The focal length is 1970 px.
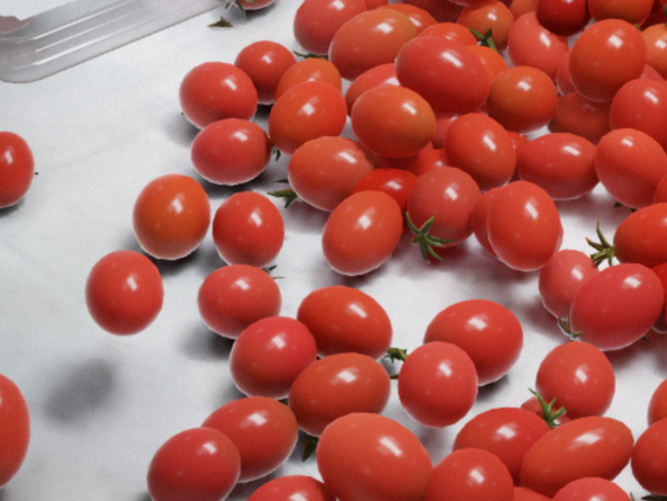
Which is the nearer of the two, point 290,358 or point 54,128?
point 290,358

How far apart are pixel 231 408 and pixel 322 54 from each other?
0.22 metres

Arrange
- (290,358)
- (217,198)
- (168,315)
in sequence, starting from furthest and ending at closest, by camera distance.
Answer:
(217,198), (168,315), (290,358)

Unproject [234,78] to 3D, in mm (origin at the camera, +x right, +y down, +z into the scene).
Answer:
(-36, -62, 712)

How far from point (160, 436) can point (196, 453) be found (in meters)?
0.04

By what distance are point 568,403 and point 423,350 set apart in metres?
0.04

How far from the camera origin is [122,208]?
2.269ft

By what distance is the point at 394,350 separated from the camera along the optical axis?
24.35 inches

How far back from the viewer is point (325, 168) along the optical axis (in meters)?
0.67

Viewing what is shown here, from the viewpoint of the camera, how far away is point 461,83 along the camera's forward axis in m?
0.68

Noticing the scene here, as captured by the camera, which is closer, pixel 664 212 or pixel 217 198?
pixel 664 212

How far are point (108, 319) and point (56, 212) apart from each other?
0.11 meters

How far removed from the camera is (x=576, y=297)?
2.028 ft

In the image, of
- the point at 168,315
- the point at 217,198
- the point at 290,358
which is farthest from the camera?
the point at 217,198

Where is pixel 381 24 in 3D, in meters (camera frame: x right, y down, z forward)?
(0.018, -0.083, 0.725)

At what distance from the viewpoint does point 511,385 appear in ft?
2.02

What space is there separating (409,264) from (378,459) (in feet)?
0.44

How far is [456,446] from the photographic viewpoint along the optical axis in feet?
1.85

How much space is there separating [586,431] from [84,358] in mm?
169

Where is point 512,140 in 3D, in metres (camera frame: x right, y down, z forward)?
(0.063, -0.039, 0.689)

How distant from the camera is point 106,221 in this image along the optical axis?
0.69 m

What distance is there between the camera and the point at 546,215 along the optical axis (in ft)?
2.04

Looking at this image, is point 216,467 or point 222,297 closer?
point 216,467
